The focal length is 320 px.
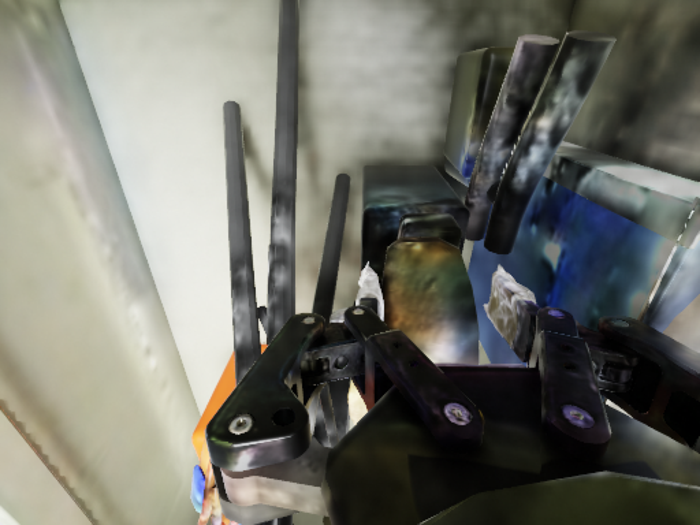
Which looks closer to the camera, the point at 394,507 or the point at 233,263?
the point at 394,507

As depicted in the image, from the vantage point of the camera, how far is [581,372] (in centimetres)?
8.3

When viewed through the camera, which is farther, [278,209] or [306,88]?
[306,88]

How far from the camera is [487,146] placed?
15.4cm

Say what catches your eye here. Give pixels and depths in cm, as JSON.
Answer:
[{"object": "dark grey rod", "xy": [495, 138], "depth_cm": 14.9}]

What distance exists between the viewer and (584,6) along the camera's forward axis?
0.19m

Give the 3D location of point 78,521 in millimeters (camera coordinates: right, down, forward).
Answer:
(-188, 179, 225)

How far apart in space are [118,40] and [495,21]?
0.789ft

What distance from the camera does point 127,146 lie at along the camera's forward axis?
0.24 metres

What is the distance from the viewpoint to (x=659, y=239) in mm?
107

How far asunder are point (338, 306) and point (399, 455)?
243 mm

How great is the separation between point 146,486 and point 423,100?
0.40 m

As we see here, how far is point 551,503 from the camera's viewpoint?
0.04 m

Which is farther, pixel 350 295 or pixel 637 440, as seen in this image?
pixel 350 295

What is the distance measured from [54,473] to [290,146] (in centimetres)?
25.2

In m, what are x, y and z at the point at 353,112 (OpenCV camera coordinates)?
(0.002, -0.105, 0.228)

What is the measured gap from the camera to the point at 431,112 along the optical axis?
0.23 metres

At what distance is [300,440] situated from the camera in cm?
7.4
